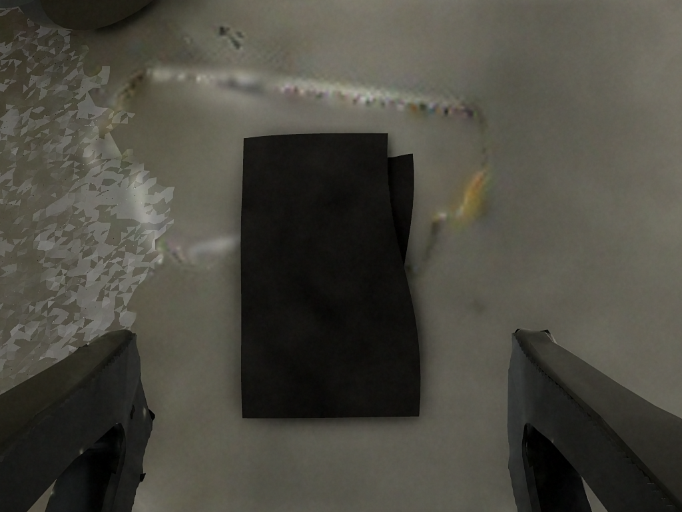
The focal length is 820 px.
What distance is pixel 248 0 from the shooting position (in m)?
0.183

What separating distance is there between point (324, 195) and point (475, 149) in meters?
0.035

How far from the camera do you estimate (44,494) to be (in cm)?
16.8

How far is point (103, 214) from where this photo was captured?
0.175 m

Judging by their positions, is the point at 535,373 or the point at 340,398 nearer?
the point at 535,373

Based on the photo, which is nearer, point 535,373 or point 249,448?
point 535,373

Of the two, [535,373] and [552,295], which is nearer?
[535,373]

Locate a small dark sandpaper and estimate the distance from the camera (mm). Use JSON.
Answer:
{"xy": [333, 288], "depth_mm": 167}

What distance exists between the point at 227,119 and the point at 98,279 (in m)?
0.044

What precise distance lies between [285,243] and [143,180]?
0.035 meters

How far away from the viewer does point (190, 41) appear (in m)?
0.181

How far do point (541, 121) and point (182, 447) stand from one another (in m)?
0.104

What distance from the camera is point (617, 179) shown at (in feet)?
0.581

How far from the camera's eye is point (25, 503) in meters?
0.078

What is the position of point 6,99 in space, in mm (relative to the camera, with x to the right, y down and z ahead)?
(-73, -34, 179)

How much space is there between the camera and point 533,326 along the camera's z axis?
17.3 centimetres

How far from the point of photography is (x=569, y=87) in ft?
0.591

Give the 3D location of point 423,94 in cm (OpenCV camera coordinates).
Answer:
(1.8, -3.6, 18.0)
